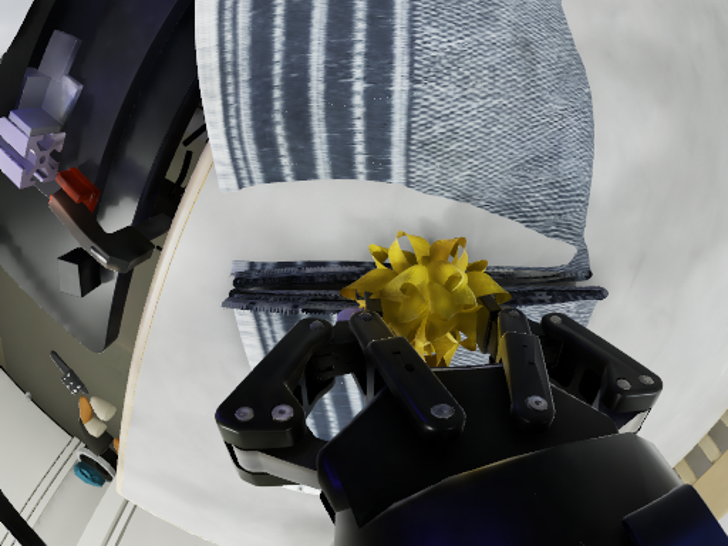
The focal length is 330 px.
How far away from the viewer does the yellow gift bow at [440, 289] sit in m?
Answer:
0.137 m.
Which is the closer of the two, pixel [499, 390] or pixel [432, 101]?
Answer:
Pixel [499, 390].
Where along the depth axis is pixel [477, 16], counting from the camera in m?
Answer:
0.124 m.
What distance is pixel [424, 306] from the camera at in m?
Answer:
0.151 m.
